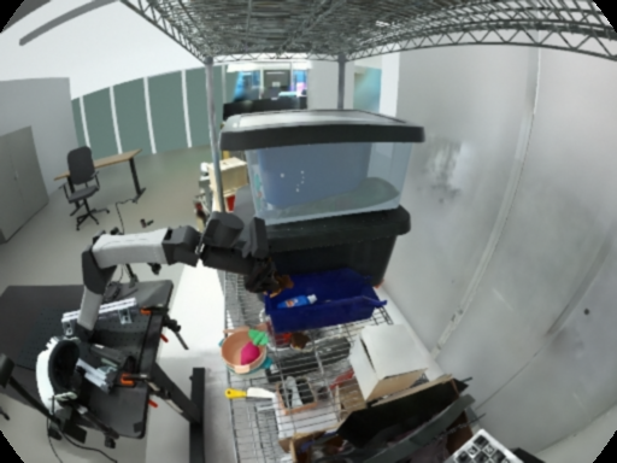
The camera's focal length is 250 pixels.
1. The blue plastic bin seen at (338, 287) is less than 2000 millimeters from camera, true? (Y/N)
Y
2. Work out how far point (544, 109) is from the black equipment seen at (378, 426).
Roughly 1043 millimeters
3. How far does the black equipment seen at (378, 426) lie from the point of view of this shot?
Roughly 271 millimeters
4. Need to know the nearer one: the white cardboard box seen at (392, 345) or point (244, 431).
The white cardboard box seen at (392, 345)
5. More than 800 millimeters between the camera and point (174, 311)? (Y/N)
Y
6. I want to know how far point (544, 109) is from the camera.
Roughly 533 millimeters
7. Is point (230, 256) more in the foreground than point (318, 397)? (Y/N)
Y
